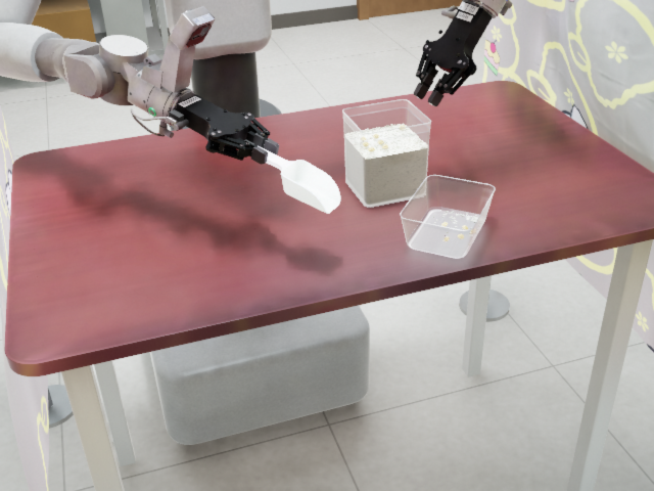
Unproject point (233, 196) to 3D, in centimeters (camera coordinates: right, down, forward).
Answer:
(-14.9, -7.7, 122.3)

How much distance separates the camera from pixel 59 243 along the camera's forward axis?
1120mm

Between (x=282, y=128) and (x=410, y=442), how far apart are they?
788mm

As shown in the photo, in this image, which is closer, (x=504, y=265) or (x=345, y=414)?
(x=504, y=265)

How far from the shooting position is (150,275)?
1045 millimetres

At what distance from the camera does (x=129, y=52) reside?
1.064m

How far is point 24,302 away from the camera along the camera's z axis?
100.3 centimetres

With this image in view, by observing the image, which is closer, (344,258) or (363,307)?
(344,258)

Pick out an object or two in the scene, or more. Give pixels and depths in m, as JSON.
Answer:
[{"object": "white plastic scoop", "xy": [325, 190], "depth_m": 1.025}, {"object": "small clear container", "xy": [446, 191], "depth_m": 1.153}]

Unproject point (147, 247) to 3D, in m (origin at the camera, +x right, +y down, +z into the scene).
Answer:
(-0.258, 0.002, 1.106)

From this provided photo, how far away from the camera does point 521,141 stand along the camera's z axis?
4.467 ft

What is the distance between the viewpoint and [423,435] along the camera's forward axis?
1772 mm

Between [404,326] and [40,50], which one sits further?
[404,326]

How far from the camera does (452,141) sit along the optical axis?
4.493ft

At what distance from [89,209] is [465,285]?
131.9cm

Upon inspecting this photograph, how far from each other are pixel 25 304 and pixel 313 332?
78.1cm

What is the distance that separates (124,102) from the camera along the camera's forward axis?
1098 millimetres

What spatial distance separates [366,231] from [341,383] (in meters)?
0.688
